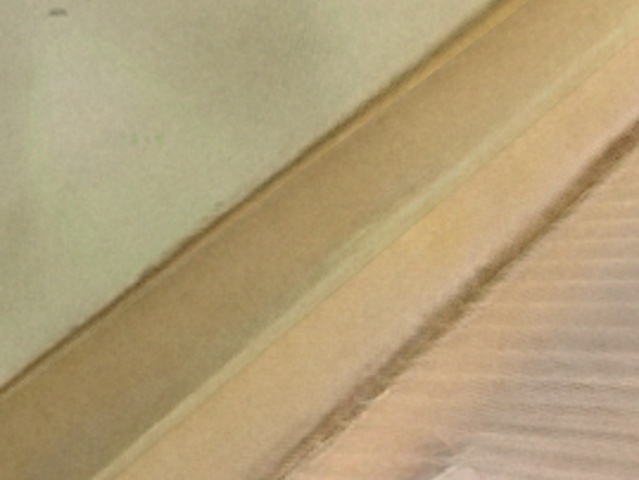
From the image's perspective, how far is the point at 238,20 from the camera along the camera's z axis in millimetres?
298

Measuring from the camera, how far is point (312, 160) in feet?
1.023

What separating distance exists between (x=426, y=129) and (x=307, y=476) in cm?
10.0

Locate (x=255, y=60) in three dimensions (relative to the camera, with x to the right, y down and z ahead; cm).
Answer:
(-1.4, -3.8, 30.1)

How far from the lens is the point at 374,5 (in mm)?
327

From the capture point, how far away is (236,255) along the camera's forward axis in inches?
10.93

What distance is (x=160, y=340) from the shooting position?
251 mm

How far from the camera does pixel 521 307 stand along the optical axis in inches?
9.99

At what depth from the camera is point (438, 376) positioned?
24.2cm

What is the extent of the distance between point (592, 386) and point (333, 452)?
0.042 m

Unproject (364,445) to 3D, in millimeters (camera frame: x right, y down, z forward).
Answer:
(7, 33, 230)

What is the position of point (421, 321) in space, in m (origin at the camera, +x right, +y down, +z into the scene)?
(0.018, 0.014, 0.256)

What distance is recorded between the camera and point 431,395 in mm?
237

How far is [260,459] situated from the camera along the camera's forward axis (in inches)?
8.97
